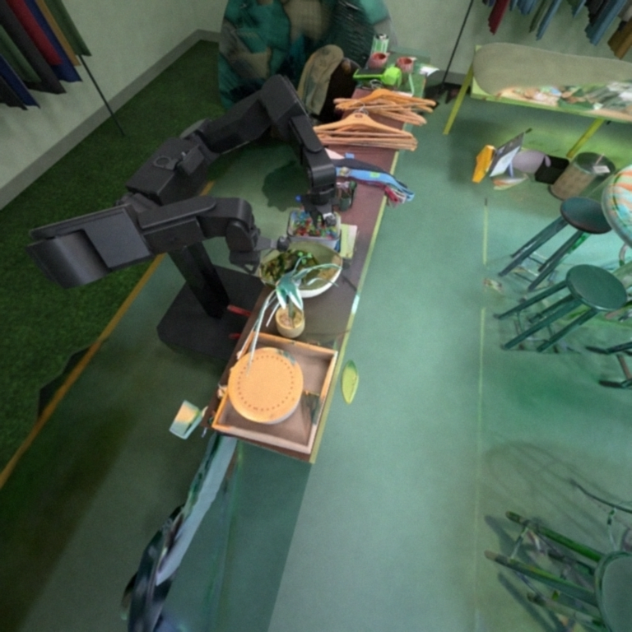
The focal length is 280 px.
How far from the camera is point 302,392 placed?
703 millimetres

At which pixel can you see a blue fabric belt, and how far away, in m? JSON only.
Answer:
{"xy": [408, 197], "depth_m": 1.102}

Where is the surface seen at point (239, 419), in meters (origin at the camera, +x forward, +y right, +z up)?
(0.671, -0.184, -0.246)

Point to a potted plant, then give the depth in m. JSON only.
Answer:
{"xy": [288, 327], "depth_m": 0.743}

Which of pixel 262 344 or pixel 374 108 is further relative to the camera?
pixel 374 108

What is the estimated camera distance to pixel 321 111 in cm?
198.2

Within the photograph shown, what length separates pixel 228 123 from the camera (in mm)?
901

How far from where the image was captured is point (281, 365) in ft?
2.065

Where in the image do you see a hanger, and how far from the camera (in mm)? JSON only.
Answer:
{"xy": [420, 100], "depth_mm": 1348}

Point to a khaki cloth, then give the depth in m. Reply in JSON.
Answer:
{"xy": [330, 58], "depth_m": 1.822}

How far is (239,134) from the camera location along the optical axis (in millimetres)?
915

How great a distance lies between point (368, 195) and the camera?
1094mm

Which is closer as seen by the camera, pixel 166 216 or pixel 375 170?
pixel 166 216

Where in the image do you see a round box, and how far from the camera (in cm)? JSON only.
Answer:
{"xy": [272, 368], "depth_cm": 62.6}

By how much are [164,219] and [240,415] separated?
1.505ft

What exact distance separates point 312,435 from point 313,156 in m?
0.670

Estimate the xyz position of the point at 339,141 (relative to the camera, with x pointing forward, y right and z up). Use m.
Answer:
(1.197, 0.100, 0.744)

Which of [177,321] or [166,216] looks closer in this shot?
[166,216]

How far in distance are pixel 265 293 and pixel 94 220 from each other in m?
0.457

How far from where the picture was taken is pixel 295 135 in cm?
74.5

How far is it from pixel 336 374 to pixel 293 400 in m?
0.198

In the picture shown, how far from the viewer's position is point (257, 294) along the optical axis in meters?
1.835
